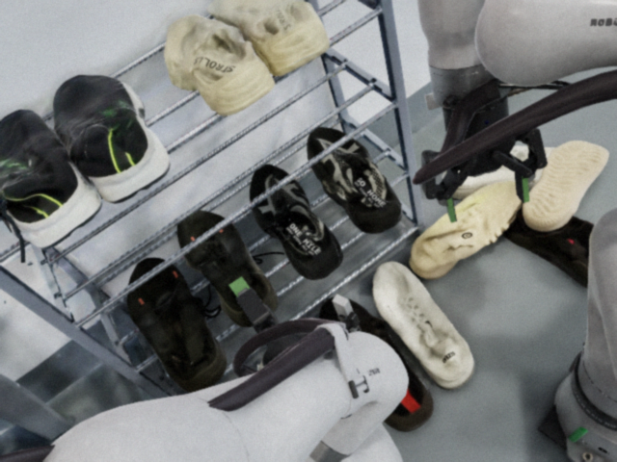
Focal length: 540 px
In terms of distance from the camera, does the black shoe at <176, 330> exceed the cream sneaker at <473, 212>? Answer yes or no.
no
What's the range from the camera to pixel <574, 110> in inches?
I'd say 18.2 in.
Note to self: check how much farther pixel <510, 110> is from the camera than pixel <577, 154>. (in inches)
Looks like 6.9 in.
Distance from camera: which is greater, pixel <49, 401> or the metal shoe rack at <40, 305>?
Pixel <49, 401>, by depth.
